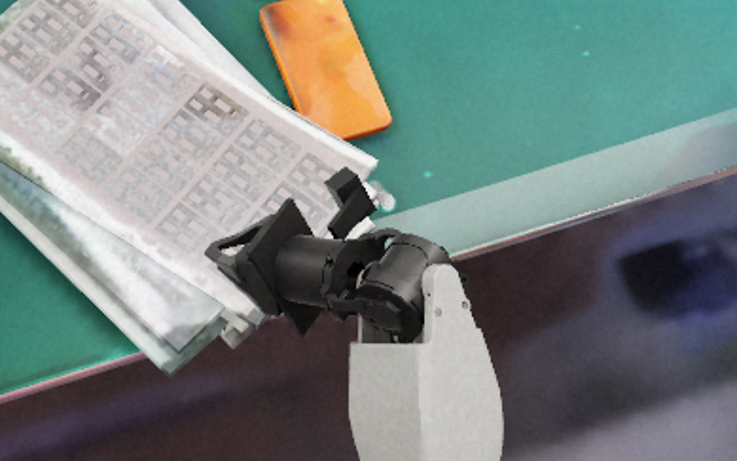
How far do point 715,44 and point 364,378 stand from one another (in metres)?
0.646

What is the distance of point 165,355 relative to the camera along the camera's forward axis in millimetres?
1547

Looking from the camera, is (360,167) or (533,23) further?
(533,23)

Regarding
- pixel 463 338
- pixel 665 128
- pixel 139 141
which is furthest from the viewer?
pixel 665 128

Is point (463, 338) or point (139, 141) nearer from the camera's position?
point (463, 338)

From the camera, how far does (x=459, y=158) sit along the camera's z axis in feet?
5.574

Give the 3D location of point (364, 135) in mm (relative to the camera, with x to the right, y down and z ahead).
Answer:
(-4, -94, 1693)

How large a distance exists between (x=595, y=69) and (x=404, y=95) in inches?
7.96

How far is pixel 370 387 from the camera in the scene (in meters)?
1.347

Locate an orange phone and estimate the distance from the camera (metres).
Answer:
[324,52], 1.721 metres

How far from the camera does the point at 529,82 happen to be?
1.745 metres

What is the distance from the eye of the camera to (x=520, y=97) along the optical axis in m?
1.736

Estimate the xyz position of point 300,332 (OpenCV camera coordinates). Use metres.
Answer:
(-0.058, 0.087, 1.446)

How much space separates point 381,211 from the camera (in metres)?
1.665

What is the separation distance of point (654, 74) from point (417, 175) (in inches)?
10.93

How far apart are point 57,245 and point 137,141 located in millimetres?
125

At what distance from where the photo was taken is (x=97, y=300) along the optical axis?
5.127ft

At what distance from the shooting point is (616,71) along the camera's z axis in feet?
5.779
